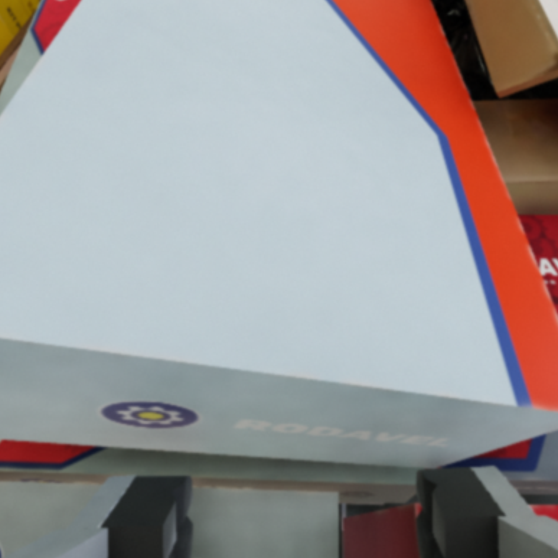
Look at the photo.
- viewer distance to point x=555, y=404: 8.8 cm
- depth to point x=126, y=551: 7.4 cm
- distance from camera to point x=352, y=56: 13.1 cm
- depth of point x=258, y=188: 8.9 cm
